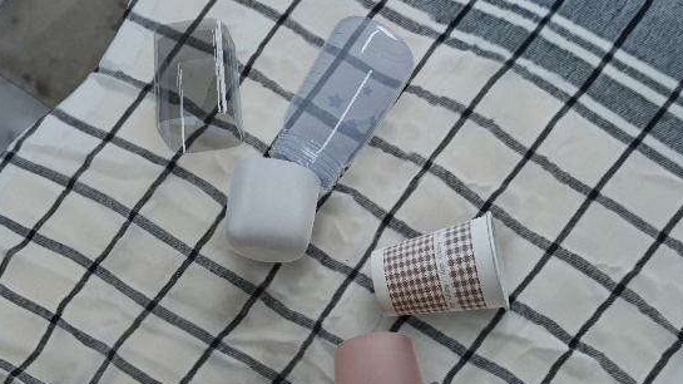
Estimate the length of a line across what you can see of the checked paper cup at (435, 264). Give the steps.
Actual size: about 5.9 cm
Endpoints: (429, 232), (445, 312)
Size in pixels = sqrt((445 - 429)^2 + (312 - 232)^2) = 82 px
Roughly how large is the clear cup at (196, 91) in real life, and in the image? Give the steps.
Actual size: about 10.3 cm
Endpoints: (189, 20), (202, 151)
Size in pixels = sqrt((202 - 189)^2 + (151 - 20)^2) = 132 px
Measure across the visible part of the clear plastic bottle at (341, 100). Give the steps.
Actual size: about 6.7 cm
Endpoints: (304, 77), (379, 124)
Size in pixels = sqrt((379 - 304)^2 + (124 - 77)^2) = 89 px
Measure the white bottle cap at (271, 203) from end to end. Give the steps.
Actual size: about 8.0 cm
Endpoints: (262, 260), (279, 159)
Size in pixels = sqrt((279 - 262)^2 + (260 - 159)^2) = 102 px
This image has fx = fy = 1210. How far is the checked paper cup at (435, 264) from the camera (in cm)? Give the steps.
Distance from the camera = focal length * actual size / size in pixels = 1210 * 5.9 / 82 = 87.1 cm
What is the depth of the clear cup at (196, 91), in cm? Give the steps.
Distance from the camera = focal length * actual size / size in pixels = 1210 * 10.3 / 132 = 94.4 cm
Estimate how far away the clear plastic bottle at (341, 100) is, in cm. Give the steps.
Distance from the camera = focal length * actual size / size in pixels = 1210 * 6.7 / 89 = 91.1 cm
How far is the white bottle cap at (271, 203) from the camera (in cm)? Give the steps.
Distance from the camera = focal length * actual size / size in pixels = 1210 * 8.0 / 102 = 94.9 cm
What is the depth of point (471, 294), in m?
0.869
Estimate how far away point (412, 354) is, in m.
0.869
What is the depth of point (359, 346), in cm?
85.6
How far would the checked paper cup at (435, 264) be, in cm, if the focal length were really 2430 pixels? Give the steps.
Distance from the camera = focal length * actual size / size in pixels = 2430 * 5.9 / 82 = 174.8 cm
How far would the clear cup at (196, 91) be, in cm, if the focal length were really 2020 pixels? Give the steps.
Distance from the camera = focal length * actual size / size in pixels = 2020 * 10.3 / 132 = 157.6 cm
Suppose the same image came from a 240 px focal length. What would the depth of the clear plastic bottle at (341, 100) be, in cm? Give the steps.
Distance from the camera = focal length * actual size / size in pixels = 240 * 6.7 / 89 = 18.1 cm
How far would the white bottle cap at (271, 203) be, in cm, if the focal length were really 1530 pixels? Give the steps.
Distance from the camera = focal length * actual size / size in pixels = 1530 * 8.0 / 102 = 120.0 cm
